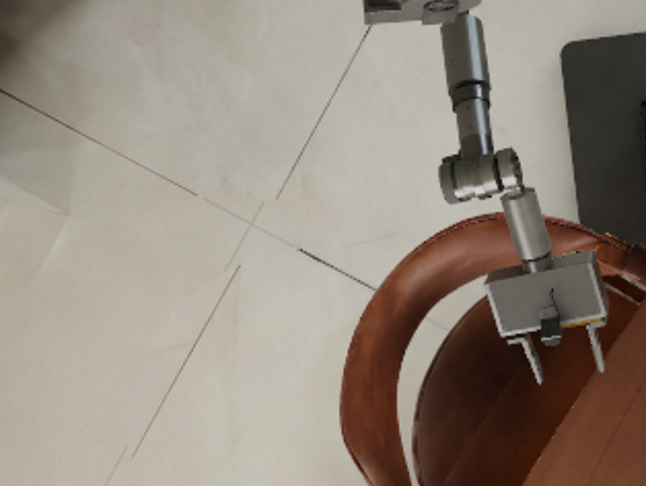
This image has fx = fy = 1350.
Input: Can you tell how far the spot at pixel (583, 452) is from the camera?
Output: Around 1.89 m.
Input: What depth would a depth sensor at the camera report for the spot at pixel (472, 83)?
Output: Around 1.82 m.
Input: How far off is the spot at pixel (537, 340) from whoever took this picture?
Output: Around 2.19 m.
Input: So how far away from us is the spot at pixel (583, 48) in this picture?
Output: Around 2.70 m.
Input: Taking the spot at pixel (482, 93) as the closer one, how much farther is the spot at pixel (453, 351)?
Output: Around 0.40 m.
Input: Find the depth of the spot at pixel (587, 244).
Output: Around 2.01 m.
